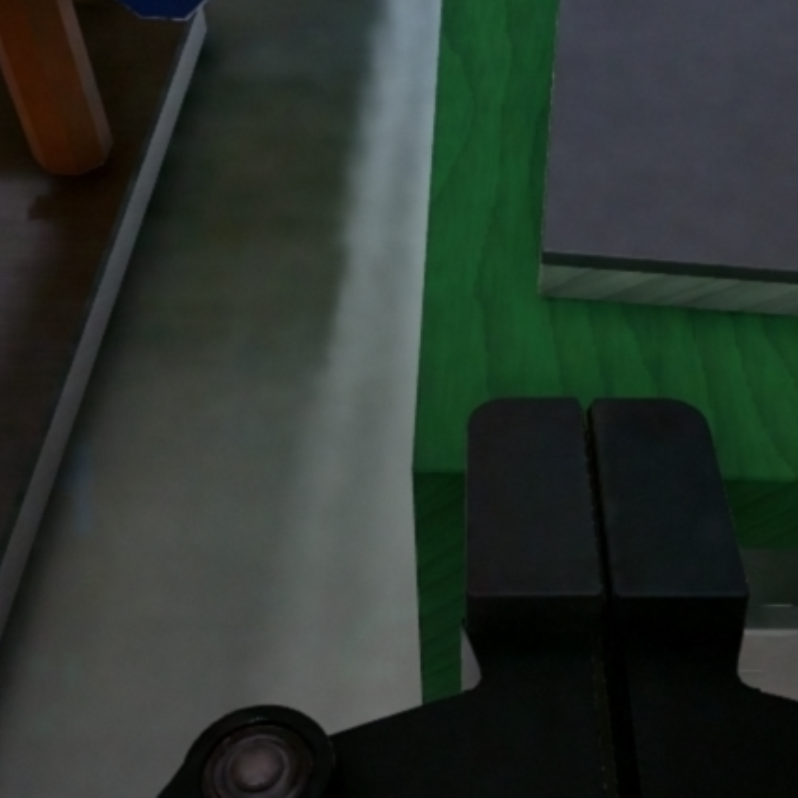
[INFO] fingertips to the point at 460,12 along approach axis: 8.6 cm
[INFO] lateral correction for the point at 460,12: left
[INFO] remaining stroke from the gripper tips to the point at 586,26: 7.2 cm
